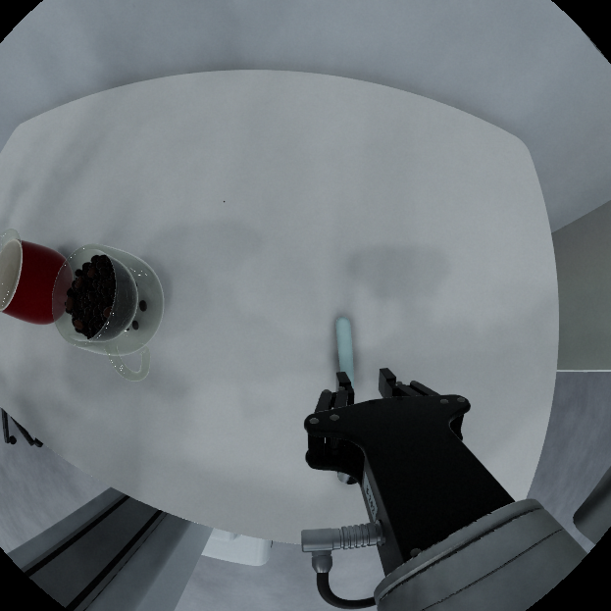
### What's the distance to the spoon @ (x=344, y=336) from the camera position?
about 8.9 inches

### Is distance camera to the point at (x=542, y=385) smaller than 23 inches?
yes

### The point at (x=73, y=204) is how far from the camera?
about 9.9 inches

